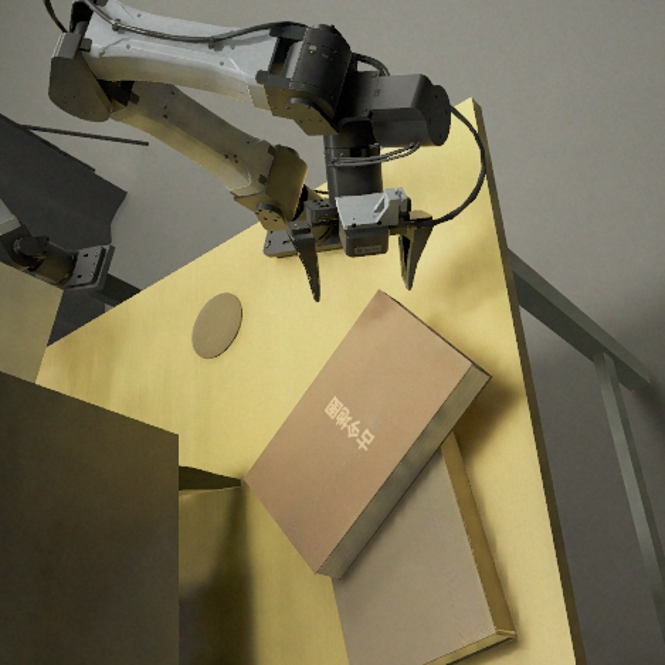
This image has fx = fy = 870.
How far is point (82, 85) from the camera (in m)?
0.842
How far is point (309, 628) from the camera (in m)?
0.960
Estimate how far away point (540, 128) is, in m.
1.993
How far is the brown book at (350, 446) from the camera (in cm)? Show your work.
Physical size ≈ 26.8 cm
Opposite edges: (285, 533), (436, 332)
Size in the image = √((436 - 285)² + (533 - 332)²) = 251 px
Distance = focal length × physical size / size in the image = 870 × 26.8 / 251 = 92.9 cm
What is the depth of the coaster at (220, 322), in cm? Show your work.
Physical size ≈ 10.2 cm
Opposite edges: (198, 354), (236, 296)
Size in the image = √((236 - 198)² + (354 - 296)²) = 69 px
Distance = focal length × physical size / size in the image = 870 × 10.2 / 69 = 128.6 cm
